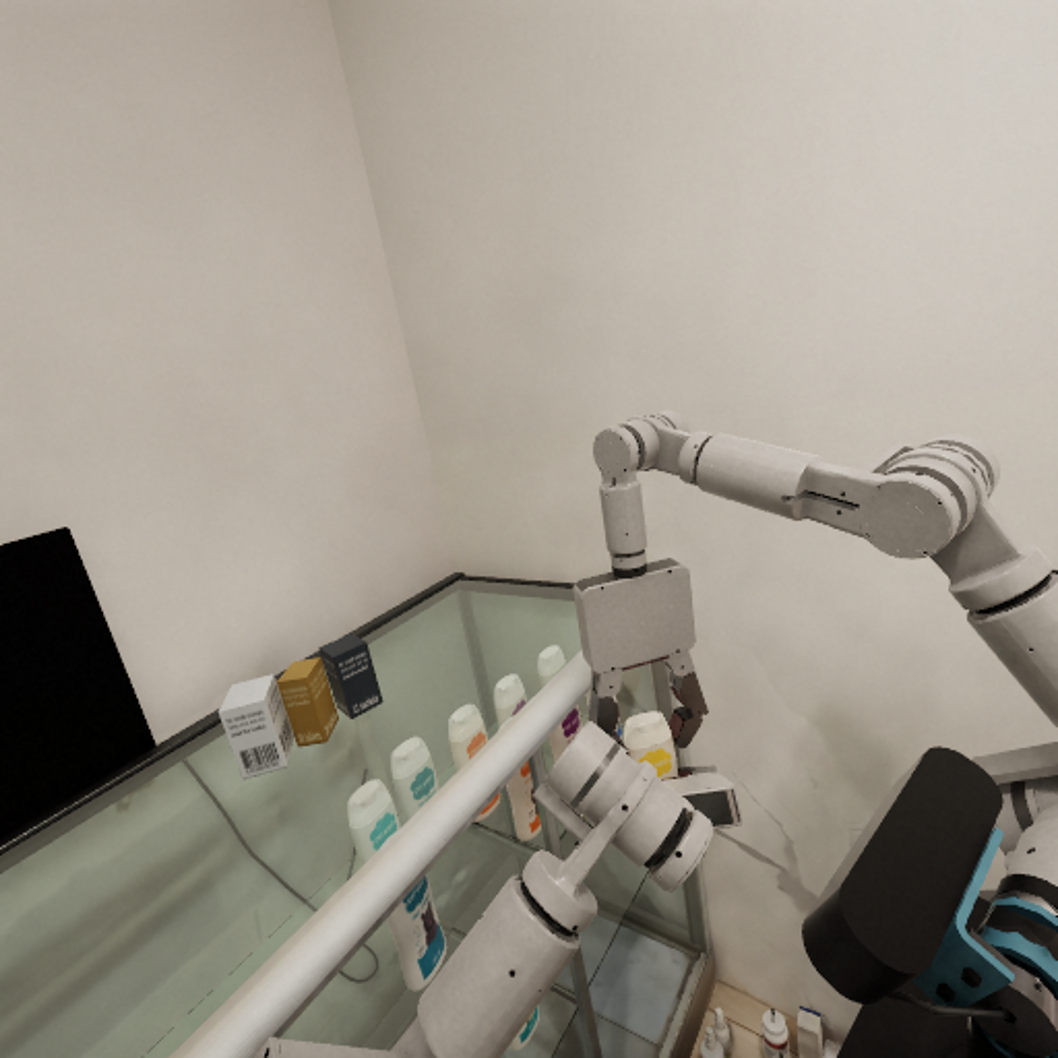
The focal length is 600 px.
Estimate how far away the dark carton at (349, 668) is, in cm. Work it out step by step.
True span ~ 12.2 cm
Edges: (340, 638), (362, 712)
Span in pixels = sqrt((362 - 340)**2 + (712 - 638)**2) = 77 px
Distance from the camera = focal length * true span / span in pixels = 600 * 12.2 / 77 = 95.1 cm
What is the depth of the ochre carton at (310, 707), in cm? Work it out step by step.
True span ~ 12.7 cm
Edges: (296, 661), (321, 743)
Span in pixels = sqrt((321 - 296)**2 + (743 - 661)**2) = 86 px
Distance from the camera = focal length * true span / span in pixels = 600 * 12.7 / 86 = 88.6 cm
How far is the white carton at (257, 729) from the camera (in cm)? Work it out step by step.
True span ~ 13.4 cm
Edges: (242, 682), (272, 772)
Span in pixels = sqrt((272 - 242)**2 + (772 - 682)**2) = 95 px
Distance from the camera = focal length * true span / span in pixels = 600 * 13.4 / 95 = 84.6 cm
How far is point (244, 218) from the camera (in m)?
1.078
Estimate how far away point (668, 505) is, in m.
1.152
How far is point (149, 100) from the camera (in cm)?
95.0
